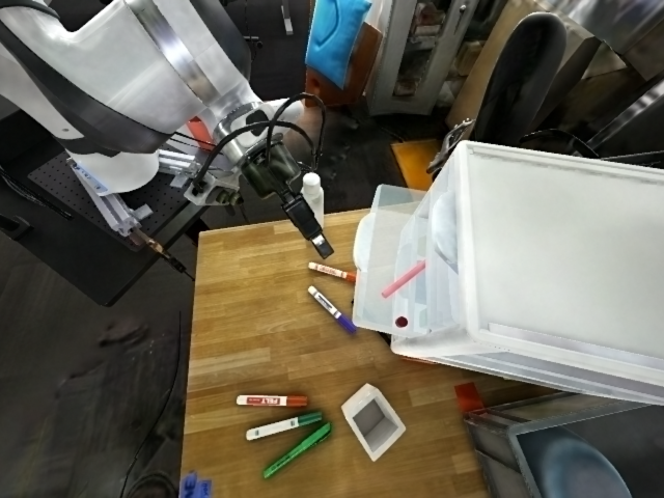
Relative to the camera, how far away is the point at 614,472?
0.345 m

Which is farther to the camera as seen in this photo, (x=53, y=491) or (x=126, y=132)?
(x=53, y=491)

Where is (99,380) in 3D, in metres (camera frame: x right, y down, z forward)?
(-1.122, 0.628, 1.069)

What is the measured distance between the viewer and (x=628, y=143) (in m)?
0.961

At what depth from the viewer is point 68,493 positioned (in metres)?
0.895

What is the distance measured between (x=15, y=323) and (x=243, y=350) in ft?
5.409

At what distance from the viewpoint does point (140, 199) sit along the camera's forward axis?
2.007 ft

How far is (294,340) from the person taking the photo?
0.491 m

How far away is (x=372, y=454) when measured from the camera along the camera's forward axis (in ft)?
1.118

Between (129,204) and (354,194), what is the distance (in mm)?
1267

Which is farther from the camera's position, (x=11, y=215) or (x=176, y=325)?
(x=176, y=325)

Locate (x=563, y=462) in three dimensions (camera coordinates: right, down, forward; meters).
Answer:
(0.328, 0.304, 0.347)

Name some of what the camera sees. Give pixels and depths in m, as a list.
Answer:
- green capped white marker (288, 425): 0.414 m
- white square pen holder (371, 432): 0.416 m

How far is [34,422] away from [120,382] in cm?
35.9

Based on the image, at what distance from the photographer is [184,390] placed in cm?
107.1

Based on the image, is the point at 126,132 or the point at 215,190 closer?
the point at 126,132

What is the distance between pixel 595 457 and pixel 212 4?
717 mm

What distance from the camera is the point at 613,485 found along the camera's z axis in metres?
0.334
